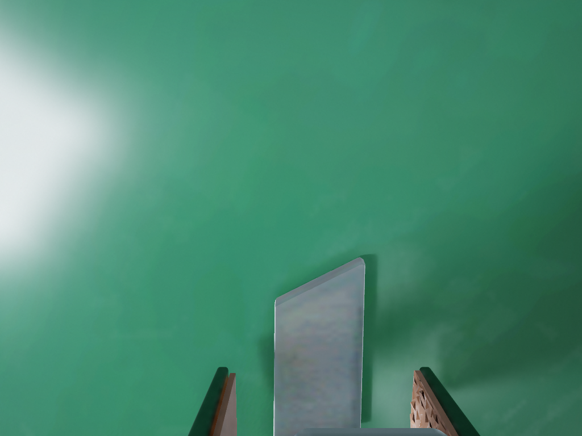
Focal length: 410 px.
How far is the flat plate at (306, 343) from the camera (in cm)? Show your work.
Actual size ≈ 3.3 cm
Opposite edges: (274, 346), (363, 347)
Size in pixels = sqrt((363 - 274)^2 + (347 - 346)^2) = 89 px
Distance = focal length * actual size / size in pixels = 410 * 3.3 / 89 = 15.2 cm
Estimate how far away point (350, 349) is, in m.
0.152
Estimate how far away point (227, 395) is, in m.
0.131
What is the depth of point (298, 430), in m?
0.166
